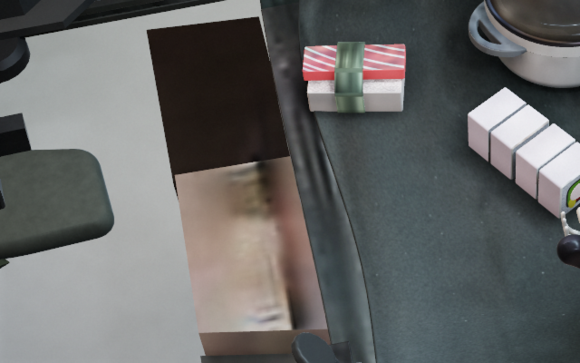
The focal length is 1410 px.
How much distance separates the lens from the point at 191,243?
137.0cm

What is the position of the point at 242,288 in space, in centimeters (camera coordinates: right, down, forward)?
(-4.5, 10.0, 133.1)

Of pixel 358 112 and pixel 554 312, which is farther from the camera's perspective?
pixel 358 112

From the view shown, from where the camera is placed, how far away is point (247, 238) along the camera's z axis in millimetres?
1366

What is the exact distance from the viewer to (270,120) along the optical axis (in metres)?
1.48

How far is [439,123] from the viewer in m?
1.04

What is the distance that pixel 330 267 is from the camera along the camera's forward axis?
0.97 m

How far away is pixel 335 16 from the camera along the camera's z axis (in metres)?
1.12

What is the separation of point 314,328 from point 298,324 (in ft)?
0.05

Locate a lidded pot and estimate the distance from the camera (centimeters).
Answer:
(549, 58), 100.5 centimeters

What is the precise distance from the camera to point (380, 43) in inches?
43.04

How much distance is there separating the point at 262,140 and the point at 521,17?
50.9cm

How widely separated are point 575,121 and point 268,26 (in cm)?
25.6

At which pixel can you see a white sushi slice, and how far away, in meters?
(548, 148), 0.964 meters

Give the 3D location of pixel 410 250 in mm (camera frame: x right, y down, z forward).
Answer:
(82, 48, 970)

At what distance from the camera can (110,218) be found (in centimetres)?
108.2

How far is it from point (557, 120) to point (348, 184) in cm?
16.0

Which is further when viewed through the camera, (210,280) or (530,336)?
(210,280)

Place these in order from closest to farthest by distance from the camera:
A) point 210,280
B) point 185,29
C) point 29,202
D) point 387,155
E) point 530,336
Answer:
point 530,336
point 387,155
point 29,202
point 210,280
point 185,29

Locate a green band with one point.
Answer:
(343,97)
